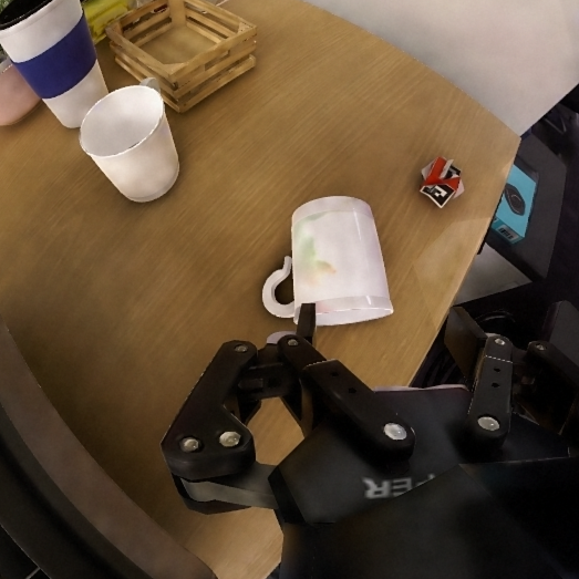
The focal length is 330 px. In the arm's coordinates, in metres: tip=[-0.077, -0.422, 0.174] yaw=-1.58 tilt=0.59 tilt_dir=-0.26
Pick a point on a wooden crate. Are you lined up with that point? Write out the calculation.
Wooden crate: at (185, 50)
Where the gripper would land: (338, 330)
Error right in the image ≈ -0.198 m
Error up in the image ≈ 0.317 m
Image right, in the arm's axes = (cos(yaw), sin(yaw)) = (cos(-1.58), sin(-1.58)) = (-0.009, -1.000)
Image up, in the arm's axes = (-sin(yaw), cos(yaw)) = (1.000, -0.009)
Move = error right × image right + error up × image up = -0.198 × (-0.009, -1.000) + 0.317 × (1.000, -0.009) = (0.319, 0.195) m
Target = tip + move = (-0.077, -0.422) + (0.319, 0.195) = (0.242, -0.227) m
Length of the move = √(0.319² + 0.195²) = 0.374 m
Lined up (within 0.02 m)? 0.374 ≥ 0.02, so no
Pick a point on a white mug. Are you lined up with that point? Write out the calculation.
White mug: at (352, 269)
Where the gripper would land: (338, 330)
Error right in the image ≈ -0.007 m, after correcting for the viewing angle (in raw pixels, the point is right of the landing spot)
Error up in the image ≈ 0.033 m
Image right, in the arm's axes = (cos(yaw), sin(yaw)) = (cos(-1.58), sin(-1.58)) = (-0.009, -1.000)
Image up, in the arm's axes = (-sin(yaw), cos(yaw)) = (1.000, -0.009)
Move = error right × image right + error up × image up = -0.007 × (-0.009, -1.000) + 0.033 × (1.000, -0.009) = (0.033, 0.007) m
Target = tip + move = (-0.077, -0.422) + (0.033, 0.007) = (-0.044, -0.415) m
Length of the move = √(0.033² + 0.007²) = 0.034 m
Lined up (within 0.02 m)? 0.034 ≥ 0.02, so no
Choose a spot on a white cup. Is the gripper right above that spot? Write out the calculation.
White cup: at (121, 141)
Where the gripper would land: (338, 330)
Error right in the image ≈ -0.215 m
Error up in the image ≈ 0.153 m
Image right, in the arm's axes = (cos(yaw), sin(yaw)) = (cos(-1.58), sin(-1.58)) = (-0.009, -1.000)
Image up, in the arm's axes = (-sin(yaw), cos(yaw)) = (1.000, -0.009)
Move = error right × image right + error up × image up = -0.215 × (-0.009, -1.000) + 0.153 × (1.000, -0.009) = (0.155, 0.214) m
Target = tip + move = (-0.077, -0.422) + (0.155, 0.214) = (0.078, -0.208) m
Length of the move = √(0.155² + 0.214²) = 0.264 m
Lined up (within 0.02 m)? 0.264 ≥ 0.02, so no
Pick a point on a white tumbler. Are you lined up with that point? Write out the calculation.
White tumbler: at (64, 39)
Where the gripper would land: (338, 330)
Error right in the image ≈ -0.270 m
Error up in the image ≈ 0.209 m
Image right, in the arm's axes = (cos(yaw), sin(yaw)) = (cos(-1.58), sin(-1.58)) = (-0.009, -1.000)
Image up, in the arm's axes = (-sin(yaw), cos(yaw)) = (1.000, -0.009)
Move = error right × image right + error up × image up = -0.270 × (-0.009, -1.000) + 0.209 × (1.000, -0.009) = (0.211, 0.268) m
Target = tip + move = (-0.077, -0.422) + (0.211, 0.268) = (0.134, -0.154) m
Length of the move = √(0.211² + 0.268²) = 0.341 m
Lined up (within 0.02 m)? 0.341 ≥ 0.02, so no
